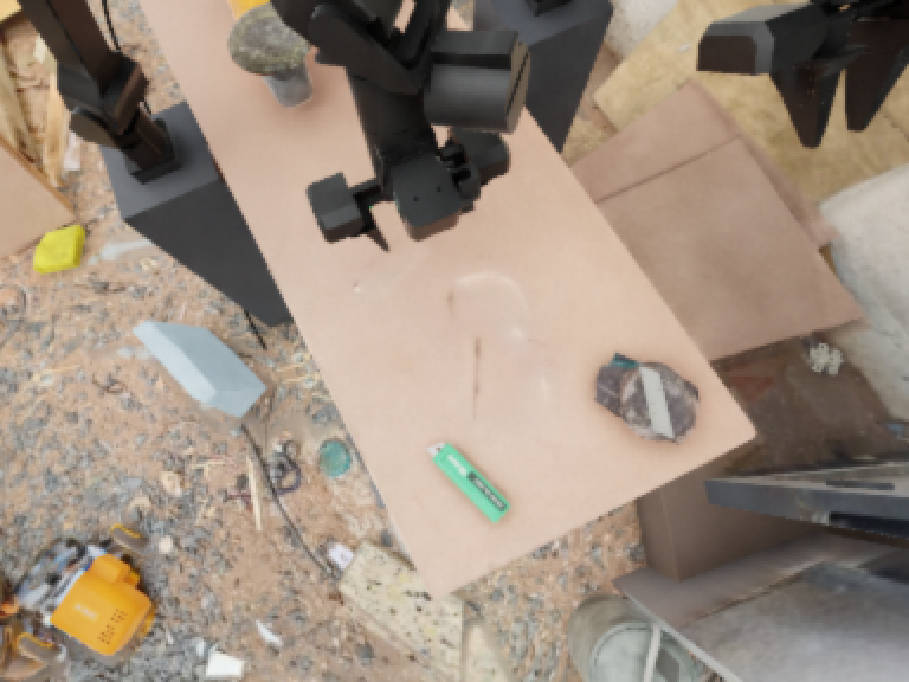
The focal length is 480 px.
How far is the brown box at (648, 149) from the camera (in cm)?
101.2
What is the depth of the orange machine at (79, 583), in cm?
94.4
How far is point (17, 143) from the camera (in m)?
1.218
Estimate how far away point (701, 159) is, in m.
0.967
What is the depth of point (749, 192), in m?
0.943
